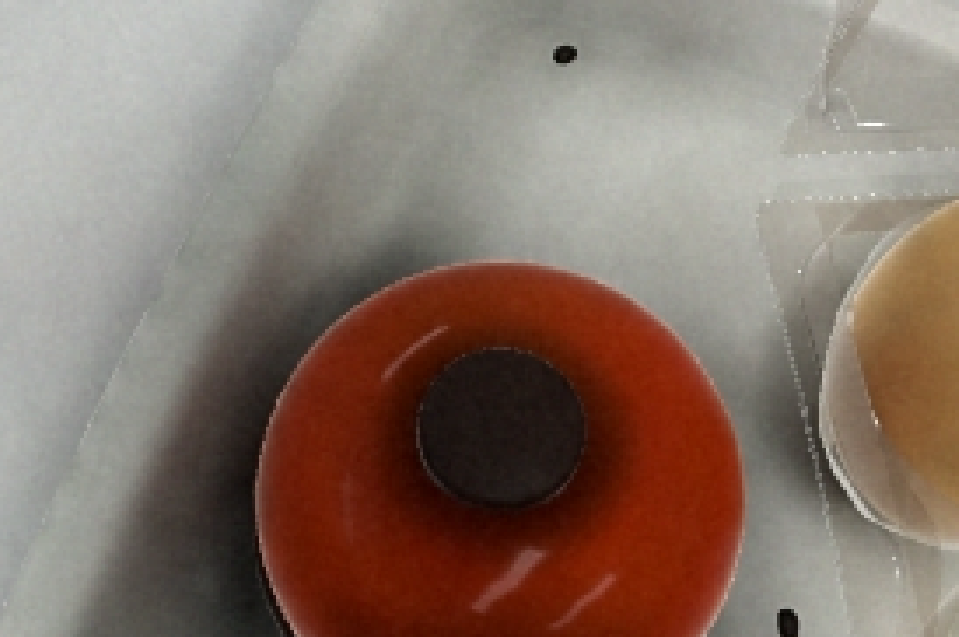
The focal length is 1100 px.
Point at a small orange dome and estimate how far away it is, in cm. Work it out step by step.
Position in the image: (400, 516)
Edges: (255, 477), (744, 483)
Size in pixels = √((744 − 255)² + (483 − 477)²) = 489 px
Physical size ≈ 6.2 cm
Depth = focal length × physical size / size in pixels = 1100 × 6.2 / 489 = 13.9 cm
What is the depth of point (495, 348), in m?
0.13
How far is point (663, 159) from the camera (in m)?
0.19
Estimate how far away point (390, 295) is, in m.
0.14
